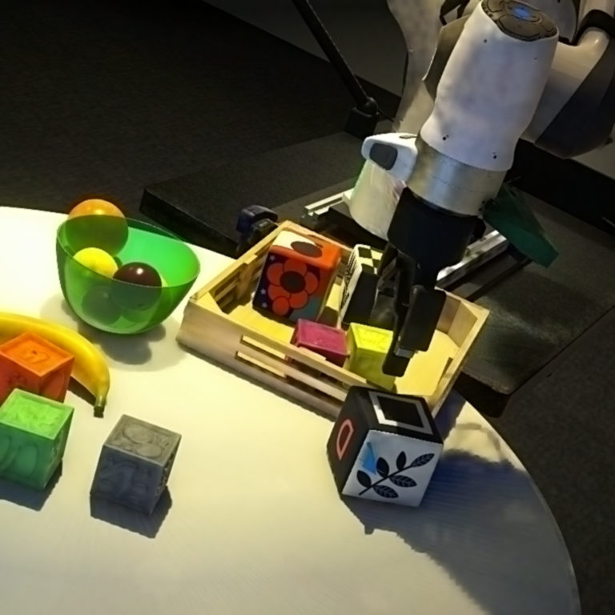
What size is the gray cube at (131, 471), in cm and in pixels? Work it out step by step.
Actual size ≈ 7.5 cm
Edges: (120, 506), (149, 422)
Size in pixels = √((149 - 120)² + (506 - 422)²) = 89 px
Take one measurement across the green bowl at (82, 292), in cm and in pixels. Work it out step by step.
Actual size ≈ 14.7 cm
Edges: (58, 274), (198, 274)
Size in pixels = 198 - 58 = 140 px
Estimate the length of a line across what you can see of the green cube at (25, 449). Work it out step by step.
Actual size ≈ 7.4 cm
Edges: (15, 481), (43, 397)
Size in pixels = √((43 - 15)² + (481 - 397)²) = 89 px
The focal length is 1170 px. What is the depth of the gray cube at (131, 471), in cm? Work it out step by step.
Depth = focal length · actual size / size in pixels = 1170 · 7.5 / 89 = 98.6 cm
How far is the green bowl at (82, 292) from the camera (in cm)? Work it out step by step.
Depth = focal length · actual size / size in pixels = 1170 · 14.7 / 140 = 122.8 cm
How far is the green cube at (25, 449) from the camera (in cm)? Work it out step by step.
Depth = focal length · actual size / size in pixels = 1170 · 7.4 / 89 = 97.3 cm
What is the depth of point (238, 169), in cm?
183.9
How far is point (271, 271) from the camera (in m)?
1.34
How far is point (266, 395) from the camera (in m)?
1.22
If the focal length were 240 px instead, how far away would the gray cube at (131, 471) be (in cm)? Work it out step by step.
Depth = focal length · actual size / size in pixels = 240 · 7.5 / 89 = 20.2 cm
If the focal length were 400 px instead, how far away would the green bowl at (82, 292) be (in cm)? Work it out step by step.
Depth = focal length · actual size / size in pixels = 400 · 14.7 / 140 = 42.0 cm
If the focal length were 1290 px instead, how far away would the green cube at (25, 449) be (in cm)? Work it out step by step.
Depth = focal length · actual size / size in pixels = 1290 · 7.4 / 89 = 107.3 cm
